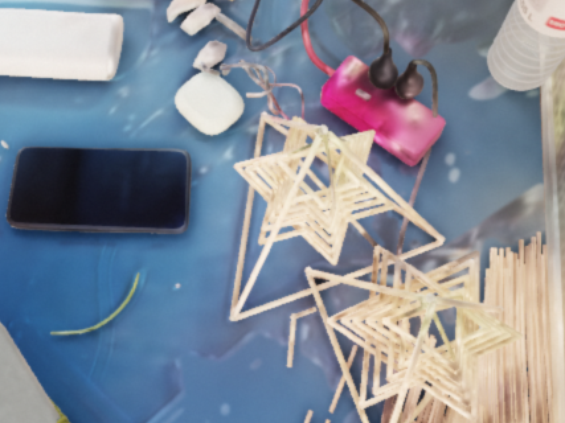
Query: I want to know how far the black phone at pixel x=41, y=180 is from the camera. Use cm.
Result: About 67.4 cm
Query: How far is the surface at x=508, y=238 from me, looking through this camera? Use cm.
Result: About 67.5 cm
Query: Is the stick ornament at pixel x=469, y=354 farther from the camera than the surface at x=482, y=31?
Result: No
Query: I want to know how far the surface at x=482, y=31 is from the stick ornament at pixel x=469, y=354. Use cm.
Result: About 34.6 cm
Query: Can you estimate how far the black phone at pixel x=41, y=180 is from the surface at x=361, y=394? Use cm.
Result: About 34.5 cm
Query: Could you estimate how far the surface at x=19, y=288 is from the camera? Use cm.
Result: About 64.5 cm
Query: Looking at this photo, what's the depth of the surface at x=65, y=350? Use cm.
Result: About 62.5 cm
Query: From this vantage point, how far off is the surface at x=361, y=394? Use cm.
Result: About 58.0 cm
